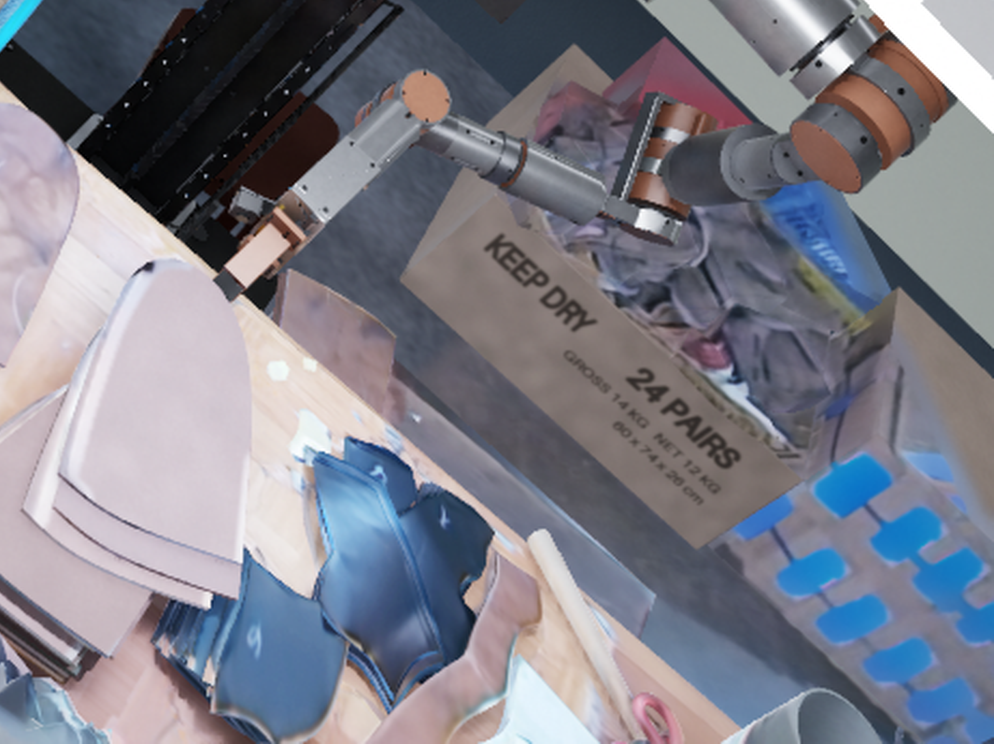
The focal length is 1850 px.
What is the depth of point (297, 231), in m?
1.63
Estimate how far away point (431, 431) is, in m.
2.30
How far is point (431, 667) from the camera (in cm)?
159.7
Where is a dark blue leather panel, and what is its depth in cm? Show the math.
Pixel: (388, 616)
Edge pixels: (314, 460), (402, 678)
Span in pixels = √((402 - 314)² + (678 - 460)²) = 235 px
Real span ≈ 20.8 cm
Depth = focal length × real span / span in pixels = 1850 × 20.8 / 235 = 163.7 cm
